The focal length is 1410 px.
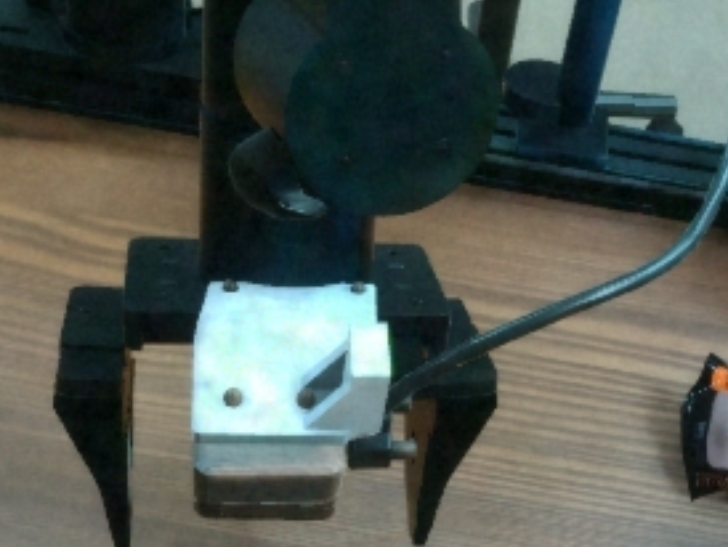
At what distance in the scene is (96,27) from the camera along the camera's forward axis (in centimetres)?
77.6

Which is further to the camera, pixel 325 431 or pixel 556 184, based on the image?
pixel 556 184

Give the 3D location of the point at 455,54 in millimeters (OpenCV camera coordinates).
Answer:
(23, -55, 359)

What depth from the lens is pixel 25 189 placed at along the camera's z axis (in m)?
0.76

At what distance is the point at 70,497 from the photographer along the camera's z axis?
0.61m

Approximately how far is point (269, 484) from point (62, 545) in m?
0.23

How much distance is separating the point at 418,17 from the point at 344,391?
0.339 ft

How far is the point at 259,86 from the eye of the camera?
0.38 m

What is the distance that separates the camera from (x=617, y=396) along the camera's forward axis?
2.242 feet

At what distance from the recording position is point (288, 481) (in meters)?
0.39

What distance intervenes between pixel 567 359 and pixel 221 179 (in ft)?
0.99

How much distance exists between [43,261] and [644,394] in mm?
302

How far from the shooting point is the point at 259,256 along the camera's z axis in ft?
1.46

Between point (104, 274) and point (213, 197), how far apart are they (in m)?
0.28

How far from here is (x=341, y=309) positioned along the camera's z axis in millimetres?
435

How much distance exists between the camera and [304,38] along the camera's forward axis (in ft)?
1.17

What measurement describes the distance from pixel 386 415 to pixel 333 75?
0.10 metres

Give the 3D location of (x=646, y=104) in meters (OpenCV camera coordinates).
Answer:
(0.422, -0.253, 2.089)

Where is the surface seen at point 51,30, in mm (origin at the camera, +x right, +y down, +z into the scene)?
(-167, -131, 802)
